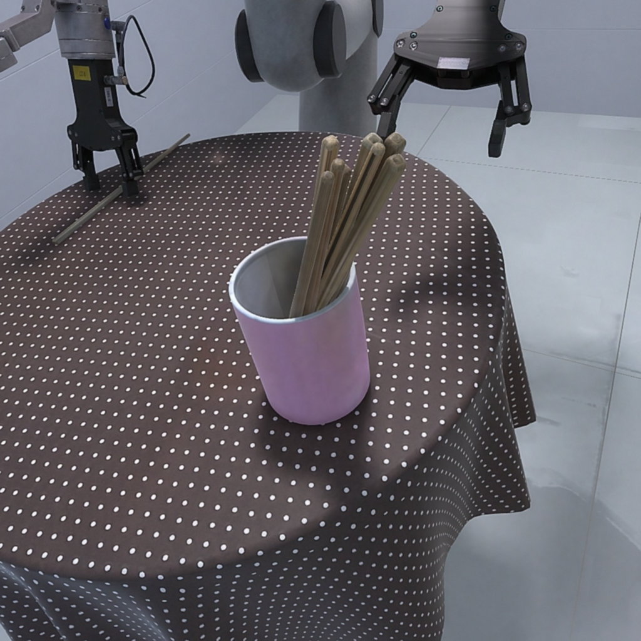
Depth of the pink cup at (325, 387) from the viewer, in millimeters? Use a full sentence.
From the viewpoint of this photo, the pink cup at (325, 387) is 352 millimeters away.
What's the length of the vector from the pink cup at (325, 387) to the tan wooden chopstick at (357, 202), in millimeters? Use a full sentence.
The straight-line distance between the pink cup at (325, 387) and the tan wooden chopstick at (357, 202) is 173 millimeters.
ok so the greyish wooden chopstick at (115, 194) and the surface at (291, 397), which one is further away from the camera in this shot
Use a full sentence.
Ranking the greyish wooden chopstick at (115, 194) and the surface at (291, 397) by depth, the farther comes out as the greyish wooden chopstick at (115, 194).
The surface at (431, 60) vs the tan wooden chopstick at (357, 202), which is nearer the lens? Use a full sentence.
Measured from the camera, the closer of the surface at (431, 60) and the tan wooden chopstick at (357, 202) is the tan wooden chopstick at (357, 202).
